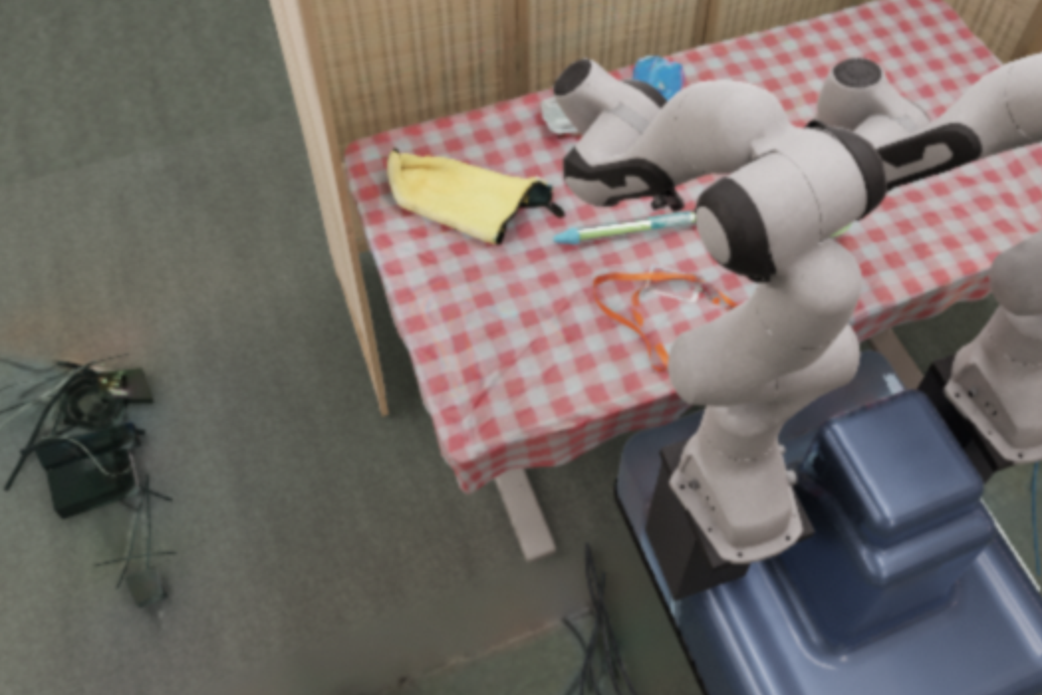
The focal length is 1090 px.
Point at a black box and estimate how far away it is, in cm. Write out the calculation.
Location: (72, 499)
Edges: (86, 459), (100, 506)
Apparent size = √((100 − 86)² + (506 − 459)²) = 49 px
Real size ≈ 10.8 cm
Distance = focal length × real size / apparent size = 1090 × 10.8 / 49 = 240.2 cm
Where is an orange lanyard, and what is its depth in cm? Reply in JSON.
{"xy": [667, 280], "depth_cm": 193.7}
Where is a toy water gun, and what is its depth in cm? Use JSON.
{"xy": [679, 219], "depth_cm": 199.2}
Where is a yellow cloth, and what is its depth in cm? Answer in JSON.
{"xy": [491, 201], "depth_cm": 198.8}
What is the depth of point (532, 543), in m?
2.36
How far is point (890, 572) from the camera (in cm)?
168.9
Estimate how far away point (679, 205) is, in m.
1.77
